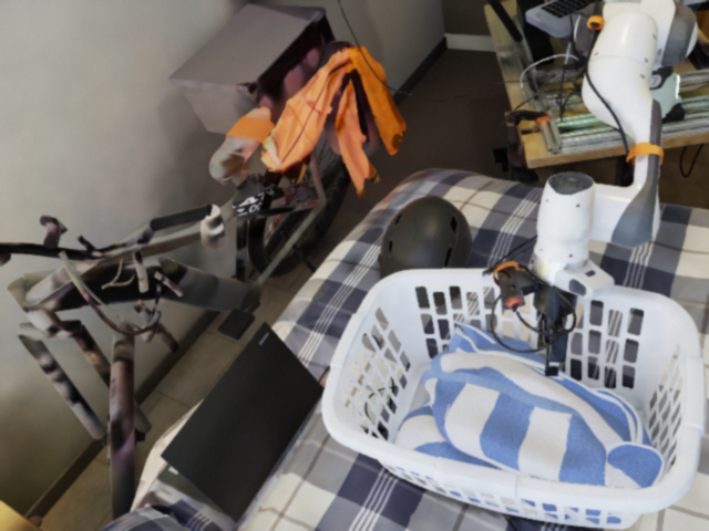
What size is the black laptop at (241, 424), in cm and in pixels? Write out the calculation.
True size ≈ 35.7 cm
Edge pixels: (193, 498), (291, 351)
Size in pixels = √((291 − 193)² + (498 − 351)²) = 177 px
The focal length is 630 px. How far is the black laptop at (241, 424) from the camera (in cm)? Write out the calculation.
Depth = focal length × true size / size in pixels = 630 × 35.7 / 177 = 127.1 cm
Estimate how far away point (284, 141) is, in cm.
184.8
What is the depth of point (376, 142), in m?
2.285
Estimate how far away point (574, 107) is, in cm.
180.7
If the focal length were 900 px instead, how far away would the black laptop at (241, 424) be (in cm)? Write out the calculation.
Depth = focal length × true size / size in pixels = 900 × 35.7 / 177 = 181.5 cm
